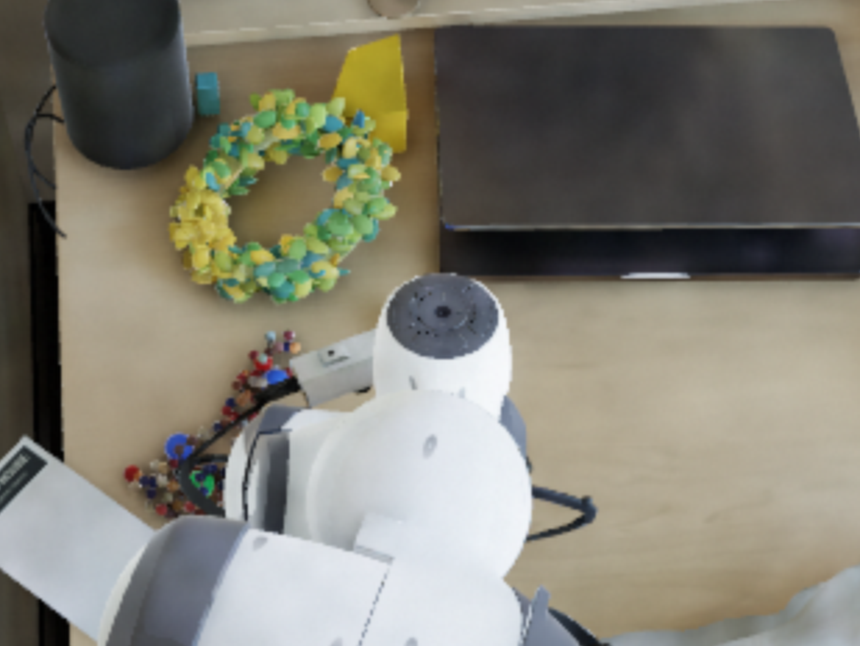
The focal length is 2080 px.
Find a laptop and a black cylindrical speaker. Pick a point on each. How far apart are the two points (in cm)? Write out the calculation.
Laptop: at (552, 135), depth ≈ 171.8 cm
Black cylindrical speaker: at (137, 51), depth ≈ 161.8 cm
Offset in the image plane ≈ 33.2 cm
Depth offset = 171.8 − 161.8 = 10.0 cm
Distance = √(offset in the image plane² + depth offset²) = √(33.2² + 10.0²) = 34.7 cm
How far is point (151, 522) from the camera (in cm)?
157.7
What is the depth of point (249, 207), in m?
1.728
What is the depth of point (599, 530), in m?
1.592
